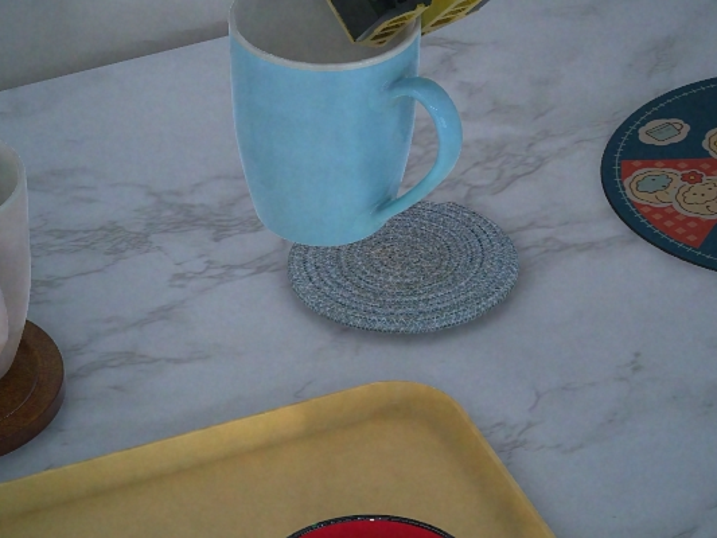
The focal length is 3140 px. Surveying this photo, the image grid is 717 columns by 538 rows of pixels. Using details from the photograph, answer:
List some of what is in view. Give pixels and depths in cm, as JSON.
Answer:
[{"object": "light blue cup", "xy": [335, 174], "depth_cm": 134.8}]

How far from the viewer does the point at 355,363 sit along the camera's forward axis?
1437mm

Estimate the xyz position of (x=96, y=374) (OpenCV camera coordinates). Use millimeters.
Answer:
(-120, 48, 1435)

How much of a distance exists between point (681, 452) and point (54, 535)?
10.89 inches

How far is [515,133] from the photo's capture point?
1.59m

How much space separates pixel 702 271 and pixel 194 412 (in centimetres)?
25.8

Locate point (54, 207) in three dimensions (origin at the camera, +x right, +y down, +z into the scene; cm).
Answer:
(-15.0, -3.0, 154.5)

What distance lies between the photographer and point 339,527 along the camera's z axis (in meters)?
1.21

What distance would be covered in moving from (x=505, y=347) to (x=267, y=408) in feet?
0.38

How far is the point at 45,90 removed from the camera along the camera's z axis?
163.2cm

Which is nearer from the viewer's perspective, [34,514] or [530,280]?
[34,514]

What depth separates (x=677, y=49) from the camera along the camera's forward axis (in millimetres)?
1651

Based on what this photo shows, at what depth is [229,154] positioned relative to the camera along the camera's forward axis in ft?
5.18

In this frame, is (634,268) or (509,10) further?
(509,10)

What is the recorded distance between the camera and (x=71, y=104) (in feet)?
5.32

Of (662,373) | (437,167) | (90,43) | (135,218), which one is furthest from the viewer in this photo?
(90,43)

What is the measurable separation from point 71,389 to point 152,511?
0.10m

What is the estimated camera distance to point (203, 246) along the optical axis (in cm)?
151.5
